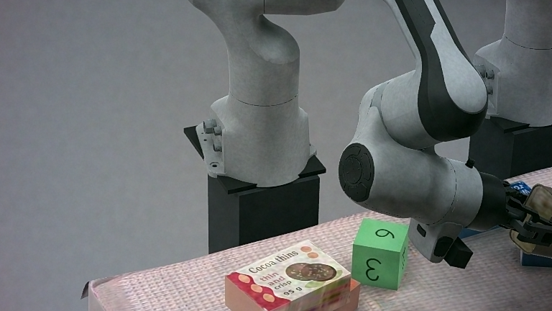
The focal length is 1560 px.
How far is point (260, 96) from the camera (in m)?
2.406
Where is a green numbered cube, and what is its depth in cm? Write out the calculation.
Position in the image: (384, 271)
Edges: (374, 286), (385, 221)
Apparent size = √((385 - 374)² + (286 - 221)²) = 66 px
Real size ≈ 9.6 cm
Depth = focal length × real size / apparent size = 1560 × 9.6 / 66 = 226.9 cm
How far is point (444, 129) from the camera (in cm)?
187.2
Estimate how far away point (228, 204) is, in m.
2.517
